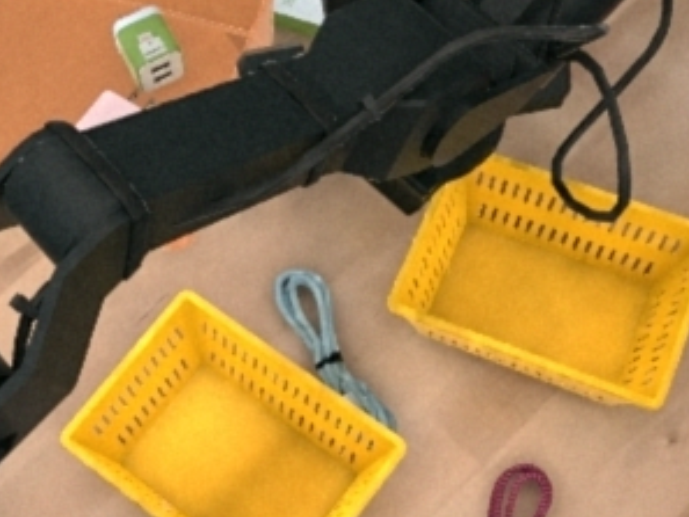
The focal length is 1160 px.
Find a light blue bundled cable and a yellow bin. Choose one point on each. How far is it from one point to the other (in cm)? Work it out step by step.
Light blue bundled cable: pixel (332, 372), depth ≈ 67.2 cm
Yellow bin: pixel (534, 321), depth ≈ 68.3 cm
Offset across the image ≈ 12.4 cm
Depth offset = 68.3 − 67.2 = 1.1 cm
Distance = √(offset across the image² + depth offset²) = √(12.4² + 1.1²) = 12.4 cm
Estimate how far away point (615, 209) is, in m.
0.534
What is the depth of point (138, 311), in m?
0.711
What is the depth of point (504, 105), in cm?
51.3
